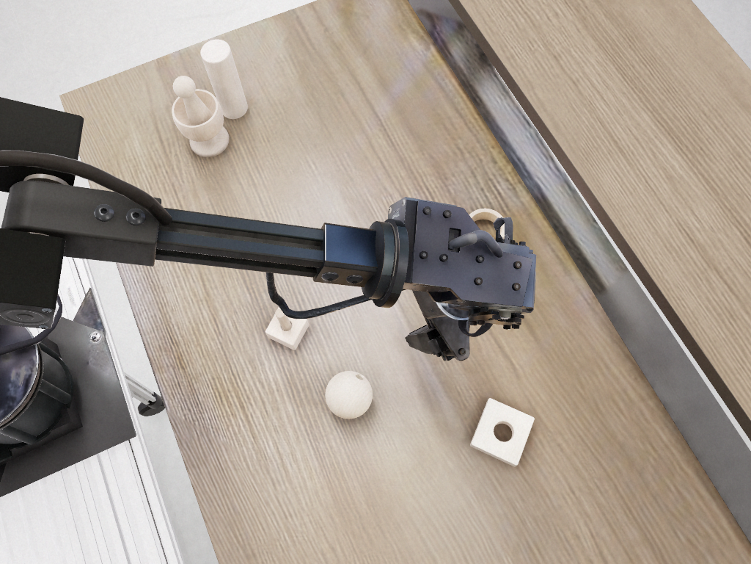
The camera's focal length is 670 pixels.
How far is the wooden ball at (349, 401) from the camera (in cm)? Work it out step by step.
Actual span ≈ 4.0 cm
Endpoints: (349, 371), (349, 418)
Span in pixels = 418 − 371 = 47 px
Distance = focal length × actual span / span in pixels = 670 × 4.0 / 47 = 57.0 cm
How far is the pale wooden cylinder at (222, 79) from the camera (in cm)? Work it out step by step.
Actual span ≈ 2.8 cm
Endpoints: (211, 83), (238, 74)
Span in pixels = √((238 − 211)² + (83 − 74)²) = 28 px
Distance = focal length × actual span / span in pixels = 670 × 2.8 / 28 = 67.0 cm
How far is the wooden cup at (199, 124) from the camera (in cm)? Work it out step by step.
Actual span ≈ 4.4 cm
Endpoints: (181, 133), (222, 115)
Span in pixels = √((222 − 181)² + (133 − 115)²) = 45 px
Distance = focal length × actual span / span in pixels = 670 × 4.4 / 45 = 65.5 cm
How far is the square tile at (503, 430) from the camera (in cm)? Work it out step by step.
Actual span ≈ 4.5 cm
Endpoints: (492, 456), (513, 408)
Span in pixels = √((513 − 492)² + (456 − 408)²) = 52 px
Distance = focal length × actual span / span in pixels = 670 × 4.5 / 52 = 58.0 cm
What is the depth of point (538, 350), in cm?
61.6
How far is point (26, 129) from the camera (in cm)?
31.3
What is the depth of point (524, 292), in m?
0.37
